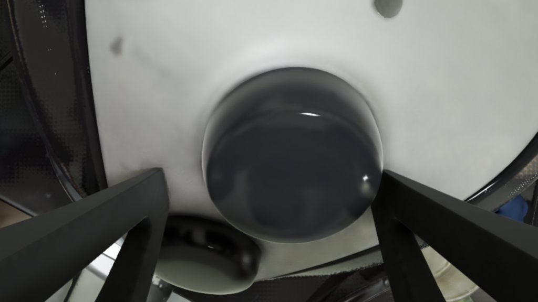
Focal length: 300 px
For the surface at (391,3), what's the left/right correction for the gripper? The left-right offset of the surface at (391,3) with respect to the end effector is 0.029 m right.
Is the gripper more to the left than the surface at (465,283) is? Yep
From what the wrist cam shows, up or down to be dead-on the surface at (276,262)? For the jaws to point directly at the surface at (276,262), the camera frame direction is down.
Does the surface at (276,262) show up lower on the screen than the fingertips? Yep.
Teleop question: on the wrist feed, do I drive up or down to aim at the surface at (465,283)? The gripper, to aim squarely at the surface at (465,283), must move in the image down.
